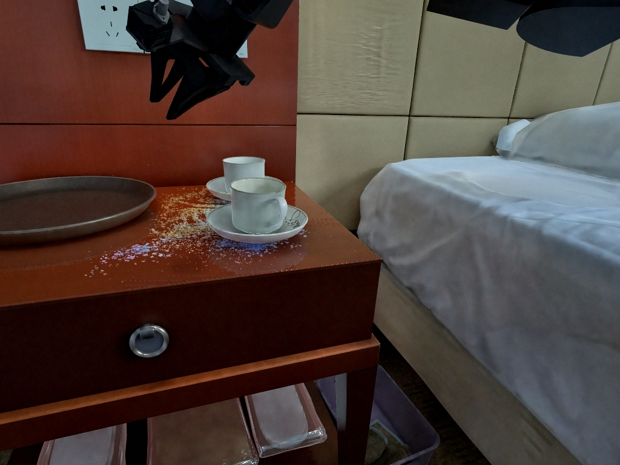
the nightstand located at (117, 329) vs the dark brown tray located at (82, 216) farther: the dark brown tray
the white cup located at (264, 198) camera distance: 44.6 cm
point (290, 226) or the white pillow located at (583, 128) farther away: the white pillow located at (583, 128)
the dark brown tray located at (82, 216) / the nightstand located at (117, 329) distance: 24.0 cm
